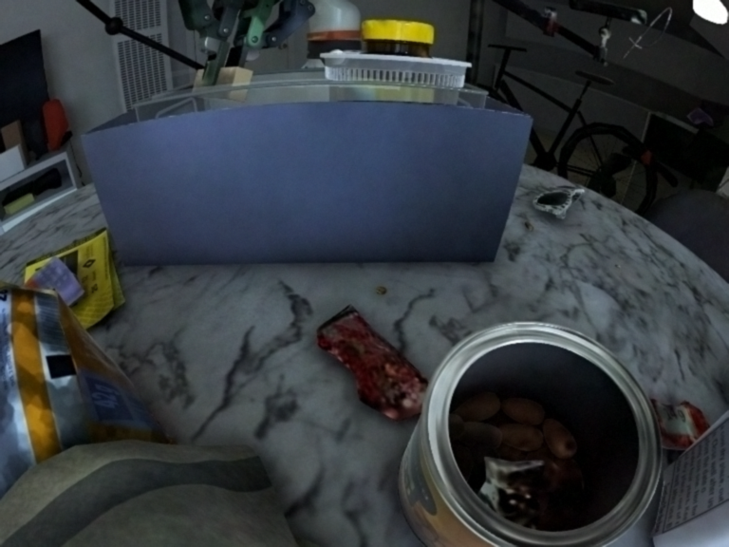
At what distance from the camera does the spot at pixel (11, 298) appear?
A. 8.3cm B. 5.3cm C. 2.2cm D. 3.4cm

A

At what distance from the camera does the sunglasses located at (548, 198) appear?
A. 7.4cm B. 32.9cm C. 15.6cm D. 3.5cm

B

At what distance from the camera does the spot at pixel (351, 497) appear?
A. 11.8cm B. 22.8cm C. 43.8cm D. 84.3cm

A

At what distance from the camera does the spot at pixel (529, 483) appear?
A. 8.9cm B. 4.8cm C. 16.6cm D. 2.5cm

A

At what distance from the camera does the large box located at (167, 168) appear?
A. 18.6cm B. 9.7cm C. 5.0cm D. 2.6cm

A

